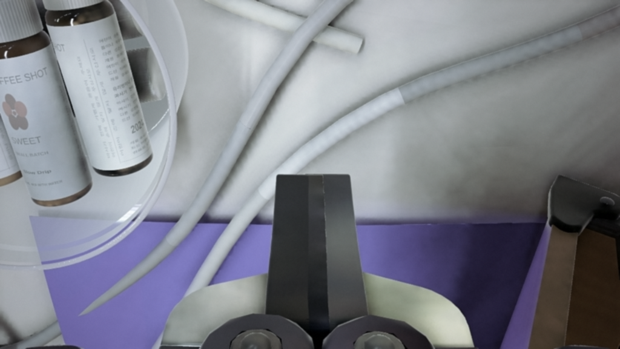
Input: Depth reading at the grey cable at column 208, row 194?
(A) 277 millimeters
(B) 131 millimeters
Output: A
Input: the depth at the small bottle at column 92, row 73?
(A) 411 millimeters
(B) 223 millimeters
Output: B
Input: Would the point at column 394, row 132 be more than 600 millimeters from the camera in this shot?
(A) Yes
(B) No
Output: B
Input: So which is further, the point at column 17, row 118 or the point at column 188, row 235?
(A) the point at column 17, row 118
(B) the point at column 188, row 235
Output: B
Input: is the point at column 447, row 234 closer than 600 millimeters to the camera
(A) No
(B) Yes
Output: B
